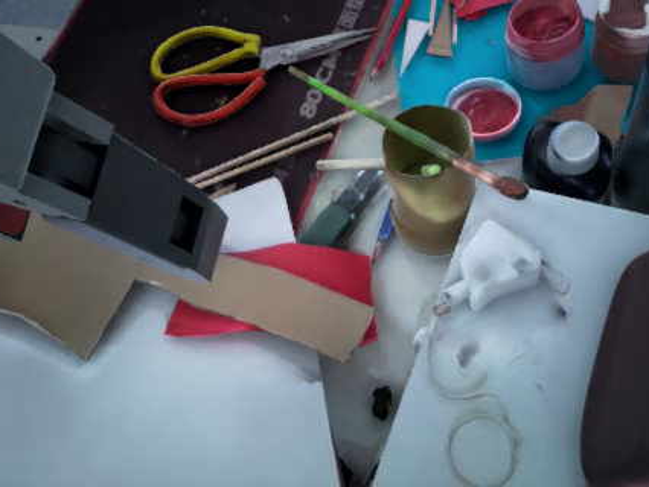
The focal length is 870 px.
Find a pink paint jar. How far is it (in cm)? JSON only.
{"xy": [535, 47], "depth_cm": 67.4}
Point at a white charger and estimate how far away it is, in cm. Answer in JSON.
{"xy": [488, 250], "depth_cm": 53.8}
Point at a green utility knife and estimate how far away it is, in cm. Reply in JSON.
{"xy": [322, 232], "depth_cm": 67.9}
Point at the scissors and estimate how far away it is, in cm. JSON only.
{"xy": [297, 54], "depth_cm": 76.8}
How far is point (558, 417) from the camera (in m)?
0.508
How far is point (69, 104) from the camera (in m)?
0.334
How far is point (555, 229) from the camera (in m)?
0.561
